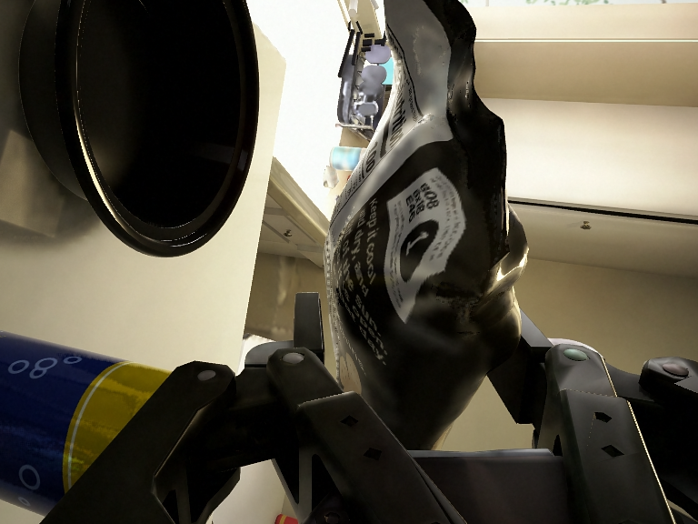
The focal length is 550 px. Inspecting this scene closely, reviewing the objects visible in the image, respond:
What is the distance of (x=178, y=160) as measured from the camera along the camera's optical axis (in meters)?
0.366

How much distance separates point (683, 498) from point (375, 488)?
0.255 ft

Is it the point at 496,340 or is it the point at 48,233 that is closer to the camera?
the point at 496,340

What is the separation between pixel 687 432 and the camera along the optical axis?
0.400ft

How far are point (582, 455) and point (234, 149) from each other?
0.321 m

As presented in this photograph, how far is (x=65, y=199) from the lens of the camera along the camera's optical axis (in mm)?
291

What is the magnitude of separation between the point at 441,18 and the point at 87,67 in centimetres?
22.0

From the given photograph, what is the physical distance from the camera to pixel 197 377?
0.366ft

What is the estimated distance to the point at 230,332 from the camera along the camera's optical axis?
1.658 feet

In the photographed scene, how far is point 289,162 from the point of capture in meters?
1.373

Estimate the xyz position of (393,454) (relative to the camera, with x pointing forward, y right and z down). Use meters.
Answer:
(0.086, 0.007, 0.030)

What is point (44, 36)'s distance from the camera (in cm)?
23.7

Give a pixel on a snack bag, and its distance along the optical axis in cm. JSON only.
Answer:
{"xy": [437, 216], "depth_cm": 11.4}

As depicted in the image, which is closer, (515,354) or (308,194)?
(515,354)

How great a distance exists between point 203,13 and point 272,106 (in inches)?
7.55

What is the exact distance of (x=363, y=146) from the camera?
2019mm

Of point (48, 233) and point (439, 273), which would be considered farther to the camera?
point (48, 233)

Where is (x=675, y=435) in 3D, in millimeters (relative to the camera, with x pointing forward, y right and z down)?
(121, 68, 36)
